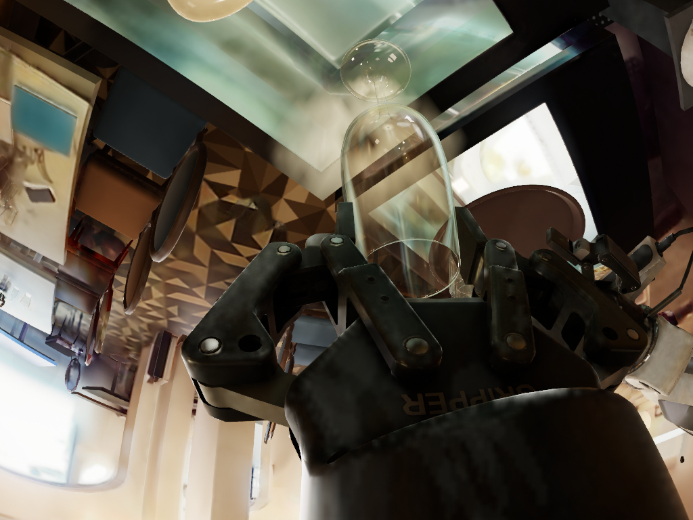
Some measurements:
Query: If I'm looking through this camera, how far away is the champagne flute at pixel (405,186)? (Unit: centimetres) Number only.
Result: 14.3
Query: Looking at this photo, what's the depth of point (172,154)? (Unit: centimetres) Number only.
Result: 134.0
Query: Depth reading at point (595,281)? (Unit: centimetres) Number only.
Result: 27.8
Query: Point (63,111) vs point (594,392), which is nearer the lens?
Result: point (594,392)
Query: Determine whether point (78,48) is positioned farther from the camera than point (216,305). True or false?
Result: True
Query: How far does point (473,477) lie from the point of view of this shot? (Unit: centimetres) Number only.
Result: 3.4
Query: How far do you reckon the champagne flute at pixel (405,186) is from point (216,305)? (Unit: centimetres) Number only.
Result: 9.1
